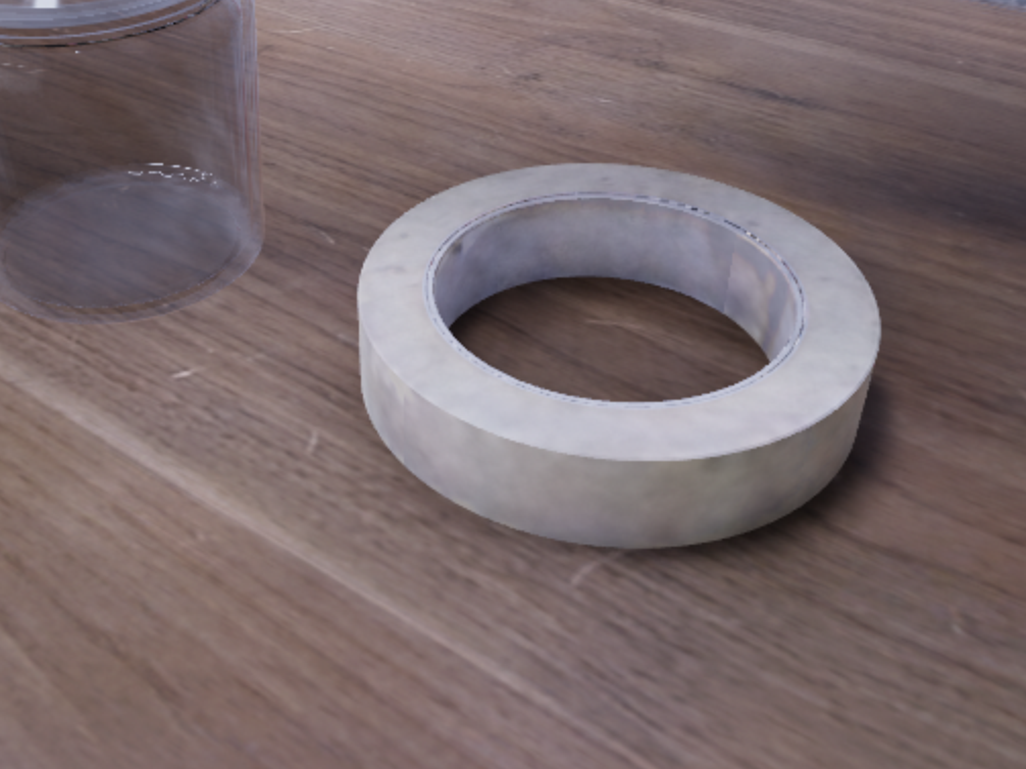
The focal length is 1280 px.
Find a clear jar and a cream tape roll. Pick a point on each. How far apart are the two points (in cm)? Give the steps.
Clear jar: at (82, 107), depth ≈ 28.4 cm
Cream tape roll: at (545, 447), depth ≈ 24.5 cm
Difference in the image plane ≈ 12.0 cm
Depth difference = 28.4 − 24.5 = 3.9 cm
Straight-line distance = √(difference in the image plane² + depth difference²) = √(12.0² + 3.9²) = 12.6 cm
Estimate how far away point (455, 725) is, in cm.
22.4
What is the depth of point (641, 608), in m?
0.24
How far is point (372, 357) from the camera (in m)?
0.28
